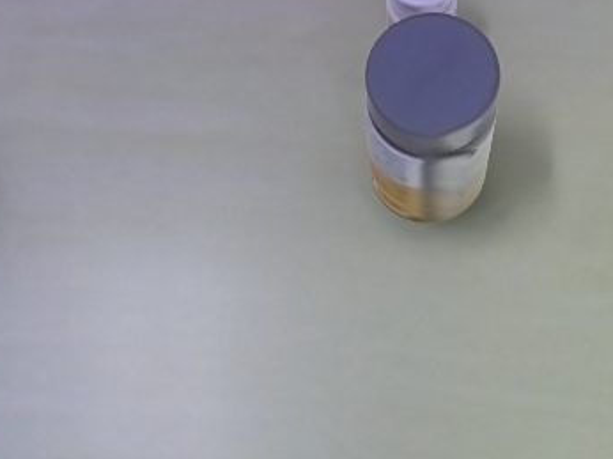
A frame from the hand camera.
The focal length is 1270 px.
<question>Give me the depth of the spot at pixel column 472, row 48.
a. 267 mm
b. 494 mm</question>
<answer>b</answer>
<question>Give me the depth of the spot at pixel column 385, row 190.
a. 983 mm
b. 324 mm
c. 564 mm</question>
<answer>c</answer>
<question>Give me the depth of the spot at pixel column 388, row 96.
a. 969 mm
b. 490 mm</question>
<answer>b</answer>
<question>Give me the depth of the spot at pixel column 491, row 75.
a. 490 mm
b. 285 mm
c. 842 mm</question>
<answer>a</answer>
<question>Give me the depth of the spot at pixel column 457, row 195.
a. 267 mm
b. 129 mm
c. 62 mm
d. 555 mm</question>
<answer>d</answer>
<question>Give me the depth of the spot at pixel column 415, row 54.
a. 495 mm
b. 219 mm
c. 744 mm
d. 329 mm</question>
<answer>a</answer>
